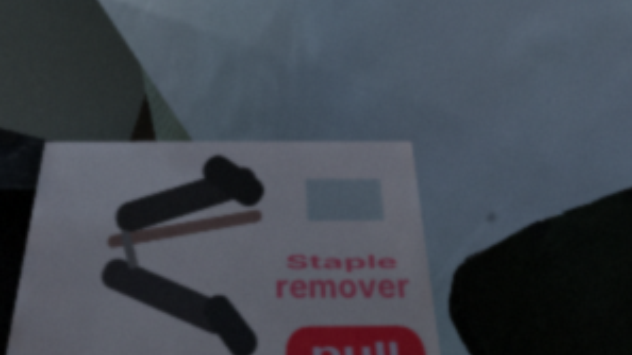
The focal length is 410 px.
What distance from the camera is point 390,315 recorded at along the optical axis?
5.7 centimetres

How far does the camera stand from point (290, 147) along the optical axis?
0.064 m

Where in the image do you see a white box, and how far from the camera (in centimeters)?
(328, 279), 5.8 centimeters

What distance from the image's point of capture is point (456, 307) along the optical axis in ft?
0.254

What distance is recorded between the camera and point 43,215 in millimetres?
55

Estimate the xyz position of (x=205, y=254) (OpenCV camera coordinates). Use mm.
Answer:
(-16, 11, 56)

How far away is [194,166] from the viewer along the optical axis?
6.1 centimetres

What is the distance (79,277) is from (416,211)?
0.050 metres

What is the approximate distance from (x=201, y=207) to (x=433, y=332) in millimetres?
37

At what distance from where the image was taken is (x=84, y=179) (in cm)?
5.8

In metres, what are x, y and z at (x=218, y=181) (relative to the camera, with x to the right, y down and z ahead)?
(-0.016, 0.001, 0.061)

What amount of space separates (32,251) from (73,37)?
6.487 ft

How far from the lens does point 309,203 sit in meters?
0.062

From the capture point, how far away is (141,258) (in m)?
0.055
